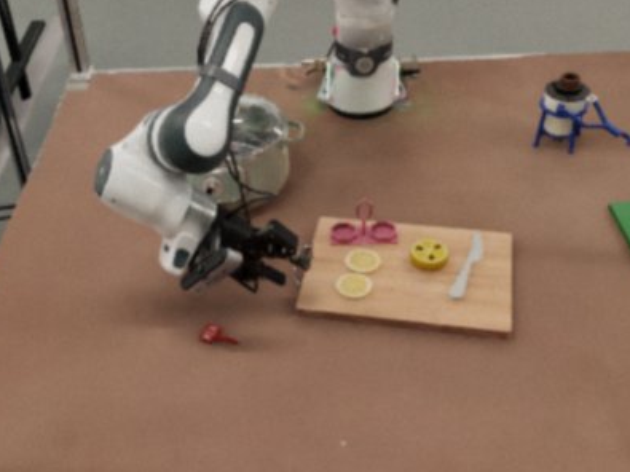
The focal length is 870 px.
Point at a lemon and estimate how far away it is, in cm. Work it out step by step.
Location: (433, 259)
Edge pixels: (409, 255), (449, 255)
Size in the image = 449 − 409 = 40 px
Physical size ≈ 6.5 cm
Depth = focal length × physical size / size in the image = 870 × 6.5 / 40 = 141.4 cm
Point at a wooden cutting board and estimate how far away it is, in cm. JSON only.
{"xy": [485, 298], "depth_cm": 137.8}
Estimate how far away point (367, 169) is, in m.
1.70
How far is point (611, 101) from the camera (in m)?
1.80
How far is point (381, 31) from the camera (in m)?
1.72
